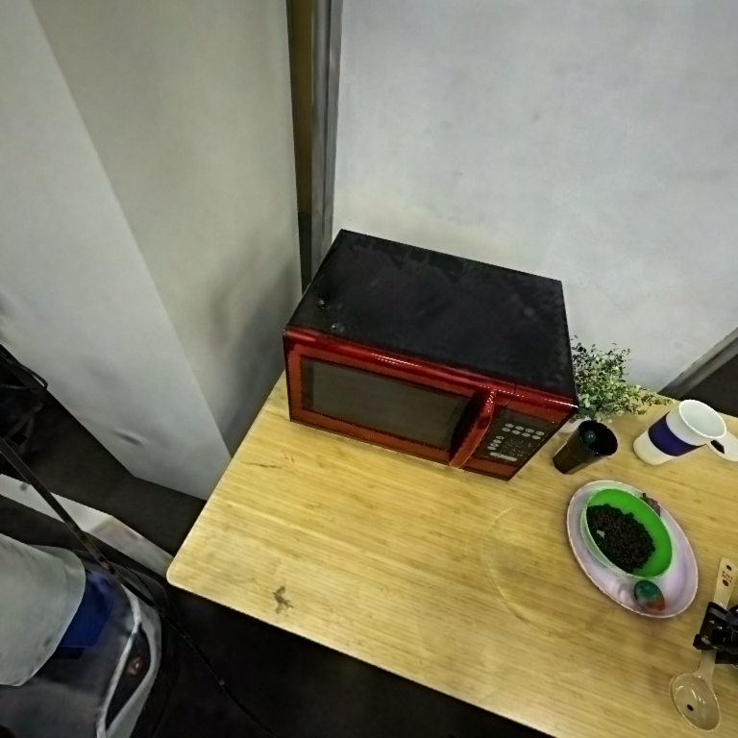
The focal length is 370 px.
I'd like the distance from the camera to the toy strawberry at <650, 593>. (in centimeters) Leave out the unit. 65.5
Which is more close to camera, the bright green bowl at <604, 514> or the spoon at <687, 684>? spoon
The dark cup at <575, 450> — depth, in centimeters? Leave out the unit. 74.9
How far away from the viewer does the spot at pixel <442, 81> sit, in centimeters? Leave out the unit. 67.5
